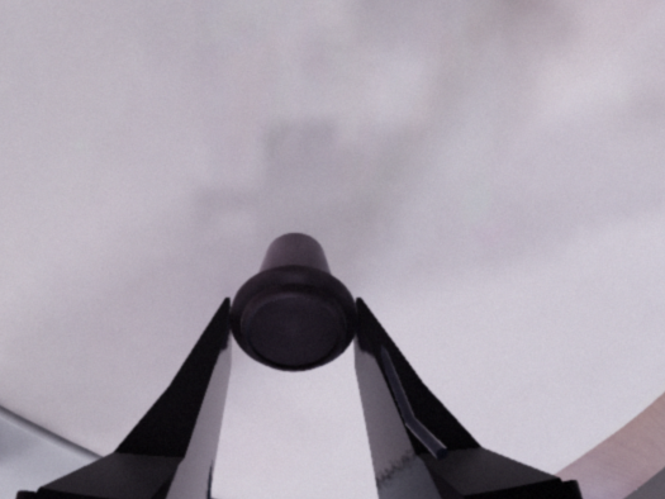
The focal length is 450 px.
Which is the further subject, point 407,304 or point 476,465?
point 407,304

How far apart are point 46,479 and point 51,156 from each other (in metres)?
0.27

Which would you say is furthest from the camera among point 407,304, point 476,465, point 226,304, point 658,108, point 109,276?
point 407,304

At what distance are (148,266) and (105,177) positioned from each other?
0.154 ft

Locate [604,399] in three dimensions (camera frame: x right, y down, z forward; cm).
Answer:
(21.4, 11.2, 29.3)

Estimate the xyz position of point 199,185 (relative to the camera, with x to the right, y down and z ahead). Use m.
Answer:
(-0.055, -0.027, 0.181)

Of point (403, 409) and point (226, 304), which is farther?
point (226, 304)

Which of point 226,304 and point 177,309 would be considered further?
point 177,309

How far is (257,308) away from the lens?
119mm

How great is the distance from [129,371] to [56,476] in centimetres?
15.2

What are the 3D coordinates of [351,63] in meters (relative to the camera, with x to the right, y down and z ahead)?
(0.009, -0.071, 0.163)

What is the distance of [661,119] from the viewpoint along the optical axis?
16.0cm

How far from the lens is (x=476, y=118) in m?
0.18

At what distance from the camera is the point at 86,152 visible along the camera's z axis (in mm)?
167

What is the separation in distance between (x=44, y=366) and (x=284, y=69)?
0.22 m

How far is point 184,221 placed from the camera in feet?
0.62

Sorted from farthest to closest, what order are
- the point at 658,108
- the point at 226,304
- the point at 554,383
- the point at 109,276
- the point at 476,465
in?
1. the point at 554,383
2. the point at 109,276
3. the point at 658,108
4. the point at 226,304
5. the point at 476,465

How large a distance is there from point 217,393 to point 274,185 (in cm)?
9.8

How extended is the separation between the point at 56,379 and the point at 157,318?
9.3 centimetres

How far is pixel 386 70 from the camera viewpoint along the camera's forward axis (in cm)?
16.5

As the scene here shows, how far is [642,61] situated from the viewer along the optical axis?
146 mm

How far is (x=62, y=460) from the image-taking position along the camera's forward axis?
10.22 inches

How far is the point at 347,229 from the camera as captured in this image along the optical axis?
0.651 feet
